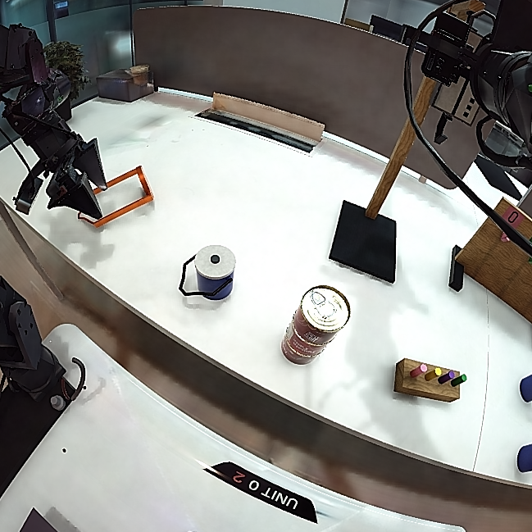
For my depth test, please say which of the dark box and the gallows at pixel column 372, row 250 is the farther object. Reply in plain English.
=> The dark box, it's more distant.
Before the grasp: does the dark red can at pixel column 306, row 328 fit within a 9.5 centimetres grip aperture?
=> yes
What distance separates the hatch cover from the camera (centimetres)? Reply in plain English.
=> The hatch cover sits about 79.0 centimetres away.
Which is nearest the camera out of the dark red can at pixel column 306, row 328 and the orange holder at pixel column 131, row 206? Reply in plain English.
=> It's the dark red can.
